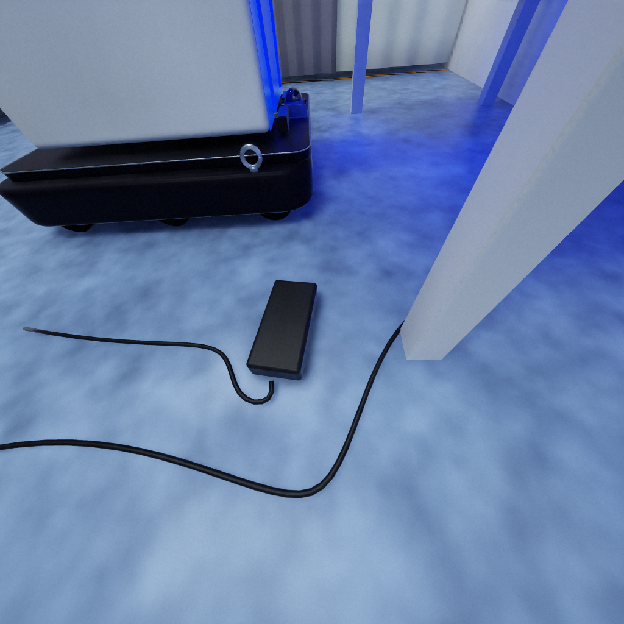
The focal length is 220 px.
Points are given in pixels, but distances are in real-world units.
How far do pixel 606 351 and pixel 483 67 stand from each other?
162.6 cm

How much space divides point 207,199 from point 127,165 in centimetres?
16.7

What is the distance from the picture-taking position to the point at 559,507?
0.223 meters

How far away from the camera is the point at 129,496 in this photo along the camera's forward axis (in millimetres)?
248

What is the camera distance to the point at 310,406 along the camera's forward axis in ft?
0.959

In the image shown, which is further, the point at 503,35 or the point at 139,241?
the point at 503,35

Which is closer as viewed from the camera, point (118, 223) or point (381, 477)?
point (381, 477)

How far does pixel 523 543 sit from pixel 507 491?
0.039 metres

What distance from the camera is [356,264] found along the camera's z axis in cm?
44.4

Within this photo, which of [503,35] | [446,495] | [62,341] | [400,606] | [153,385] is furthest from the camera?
[503,35]

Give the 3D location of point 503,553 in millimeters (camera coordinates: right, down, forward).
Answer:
(179, 225, 208)

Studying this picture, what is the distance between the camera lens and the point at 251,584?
0.205m

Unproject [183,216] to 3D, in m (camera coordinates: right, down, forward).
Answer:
(-0.290, -0.216, 0.503)

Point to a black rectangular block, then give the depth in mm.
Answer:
(276, 331), 322 mm

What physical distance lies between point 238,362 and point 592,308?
0.564m

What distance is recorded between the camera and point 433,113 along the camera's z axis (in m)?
0.962

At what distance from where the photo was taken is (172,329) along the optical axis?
377 mm

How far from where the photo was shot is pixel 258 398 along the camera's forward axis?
302mm
